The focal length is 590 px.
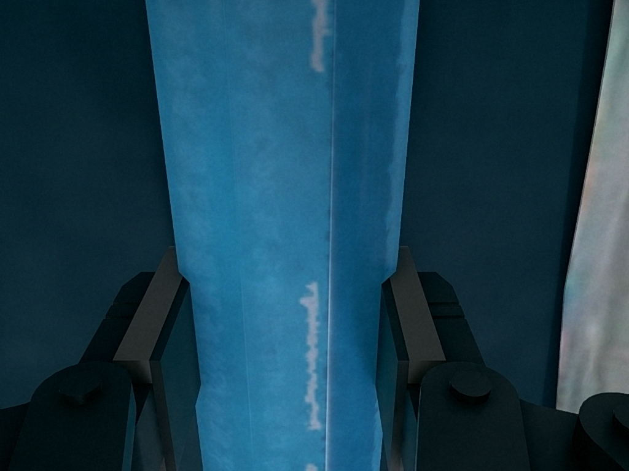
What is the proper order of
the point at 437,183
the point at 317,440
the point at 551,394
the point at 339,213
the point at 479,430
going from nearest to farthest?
the point at 479,430 < the point at 339,213 < the point at 317,440 < the point at 437,183 < the point at 551,394

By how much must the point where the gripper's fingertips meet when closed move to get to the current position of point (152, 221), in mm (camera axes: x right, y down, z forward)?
(-33, -17, 26)

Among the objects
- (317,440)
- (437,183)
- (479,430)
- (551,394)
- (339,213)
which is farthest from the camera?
(551,394)

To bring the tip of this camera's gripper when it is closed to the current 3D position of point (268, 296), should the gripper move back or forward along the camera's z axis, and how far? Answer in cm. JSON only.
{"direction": "back", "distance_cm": 1.7}

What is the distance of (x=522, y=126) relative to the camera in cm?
13.0

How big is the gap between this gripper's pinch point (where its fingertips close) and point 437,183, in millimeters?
47

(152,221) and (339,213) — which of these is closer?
(339,213)

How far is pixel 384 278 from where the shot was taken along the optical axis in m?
0.100

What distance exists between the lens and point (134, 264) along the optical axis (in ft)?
0.475

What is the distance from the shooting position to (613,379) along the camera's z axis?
0.150 meters

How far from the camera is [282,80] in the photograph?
3.19 inches

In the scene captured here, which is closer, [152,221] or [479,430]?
[479,430]

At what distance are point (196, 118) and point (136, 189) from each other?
0.188ft

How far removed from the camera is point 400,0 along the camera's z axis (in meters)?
0.080

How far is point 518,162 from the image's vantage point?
0.438ft

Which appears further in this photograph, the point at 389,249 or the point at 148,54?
the point at 148,54

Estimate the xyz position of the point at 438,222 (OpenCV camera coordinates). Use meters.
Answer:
(0.029, -0.003, 0.140)

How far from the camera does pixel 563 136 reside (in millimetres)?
131

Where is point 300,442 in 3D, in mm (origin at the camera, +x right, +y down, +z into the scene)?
(-3, 39, 111)

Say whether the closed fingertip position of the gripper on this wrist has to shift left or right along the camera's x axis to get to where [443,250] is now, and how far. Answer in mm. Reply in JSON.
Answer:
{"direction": "right", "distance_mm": 36}

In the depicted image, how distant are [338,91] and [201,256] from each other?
0.112ft

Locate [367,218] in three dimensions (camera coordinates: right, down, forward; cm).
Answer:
(0.8, -0.3, 9.2)

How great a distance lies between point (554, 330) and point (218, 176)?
10.7cm

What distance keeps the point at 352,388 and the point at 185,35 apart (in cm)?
6.5

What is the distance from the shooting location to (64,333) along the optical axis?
15.4 centimetres

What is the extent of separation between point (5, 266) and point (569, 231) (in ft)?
0.447
